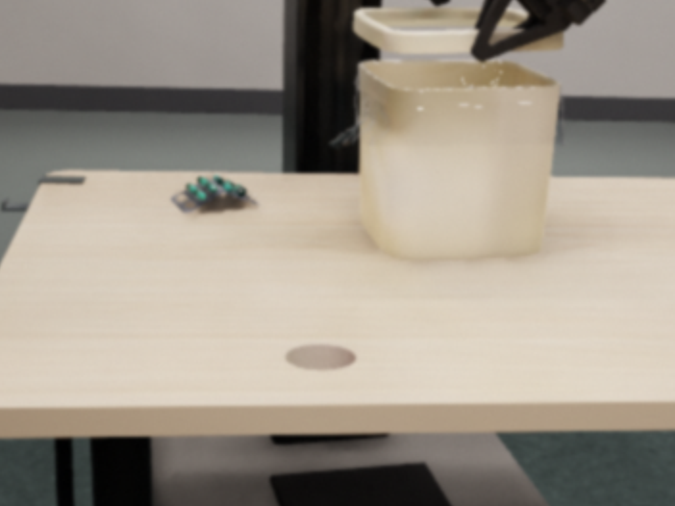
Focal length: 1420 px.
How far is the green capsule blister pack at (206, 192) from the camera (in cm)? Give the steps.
Real size ≈ 7.4 cm
Opposite edges: (171, 196), (245, 188)
Apparent size = √((245 − 171)² + (196 − 188)²) = 74 px
Depth = focal length × real size ÷ apparent size = 1420 × 7.4 ÷ 74 = 142.0 cm
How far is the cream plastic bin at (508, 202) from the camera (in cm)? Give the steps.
Real size ≈ 17.7 cm
Opposite edges: (359, 202), (547, 202)
Apparent size = 547 − 359 = 188 px
Depth = focal length × real size ÷ apparent size = 1420 × 17.7 ÷ 188 = 133.7 cm
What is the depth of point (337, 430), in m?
0.934
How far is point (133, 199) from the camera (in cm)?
136.1
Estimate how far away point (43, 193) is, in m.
1.364
